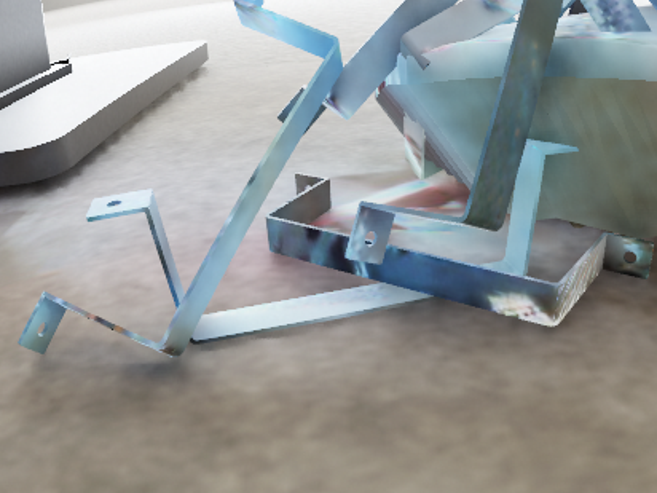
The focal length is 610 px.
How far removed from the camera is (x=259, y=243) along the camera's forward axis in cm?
30.5

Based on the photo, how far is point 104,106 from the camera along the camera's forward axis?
1.593 ft

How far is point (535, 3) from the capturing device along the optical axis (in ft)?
0.593

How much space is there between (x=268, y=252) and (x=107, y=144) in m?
0.282

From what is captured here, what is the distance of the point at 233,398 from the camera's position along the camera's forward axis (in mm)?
201

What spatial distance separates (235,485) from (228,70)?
68.1 cm

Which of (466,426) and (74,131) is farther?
(74,131)

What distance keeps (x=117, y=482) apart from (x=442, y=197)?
0.770 feet

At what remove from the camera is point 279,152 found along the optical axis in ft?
0.770

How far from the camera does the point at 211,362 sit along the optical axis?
0.721ft

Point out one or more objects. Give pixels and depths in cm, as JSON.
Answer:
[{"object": "bracket", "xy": [503, 125], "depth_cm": 18.6}]

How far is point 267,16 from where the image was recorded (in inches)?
10.07

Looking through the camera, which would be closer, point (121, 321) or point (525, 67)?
point (525, 67)

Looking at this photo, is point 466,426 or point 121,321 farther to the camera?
point 121,321

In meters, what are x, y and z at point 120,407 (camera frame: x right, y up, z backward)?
(-0.073, -0.055, -0.200)

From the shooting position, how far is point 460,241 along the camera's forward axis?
11.34 inches

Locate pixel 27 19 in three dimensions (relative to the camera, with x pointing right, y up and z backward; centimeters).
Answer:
(-34.8, 25.2, -61.0)

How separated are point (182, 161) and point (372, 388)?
28.8cm
